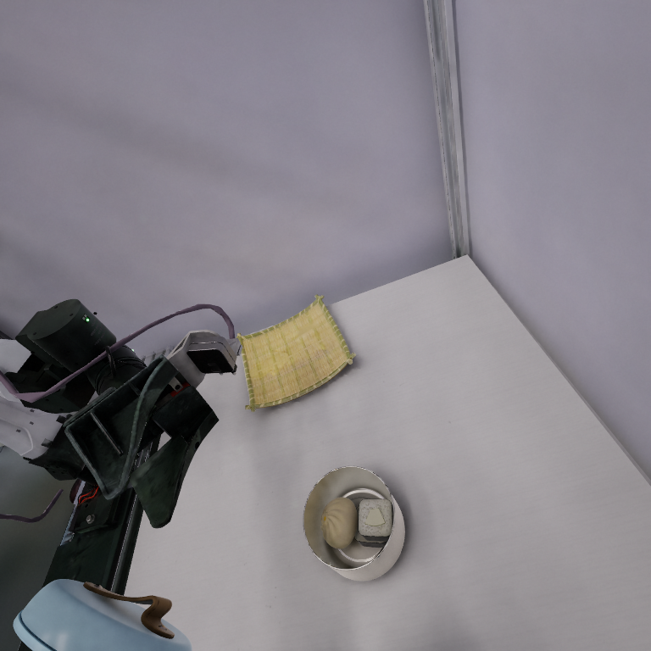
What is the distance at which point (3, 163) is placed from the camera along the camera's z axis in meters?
0.595

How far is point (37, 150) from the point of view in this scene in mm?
589

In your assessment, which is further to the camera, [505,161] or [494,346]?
[494,346]

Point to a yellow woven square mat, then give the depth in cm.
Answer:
(292, 347), 74.0 cm

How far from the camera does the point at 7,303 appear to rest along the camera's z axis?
773 mm

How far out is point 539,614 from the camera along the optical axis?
1.198 ft

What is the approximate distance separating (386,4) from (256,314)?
62.8 centimetres

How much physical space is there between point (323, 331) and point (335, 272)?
16.6cm

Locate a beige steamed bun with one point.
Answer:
[336,519]

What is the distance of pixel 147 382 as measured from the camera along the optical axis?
32.4 cm

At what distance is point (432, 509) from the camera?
46.1 cm

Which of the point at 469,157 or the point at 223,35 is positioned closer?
the point at 223,35

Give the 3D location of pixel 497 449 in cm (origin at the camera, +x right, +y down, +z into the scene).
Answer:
(23.4, 16.8, 48.4)

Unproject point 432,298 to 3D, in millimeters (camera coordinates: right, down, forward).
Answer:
(214, -53, 714)

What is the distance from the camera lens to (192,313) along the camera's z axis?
0.854m

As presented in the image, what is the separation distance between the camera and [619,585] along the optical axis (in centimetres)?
36.0

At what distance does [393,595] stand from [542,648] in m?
0.148

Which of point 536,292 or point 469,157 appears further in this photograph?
point 469,157

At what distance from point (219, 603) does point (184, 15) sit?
80.4 cm
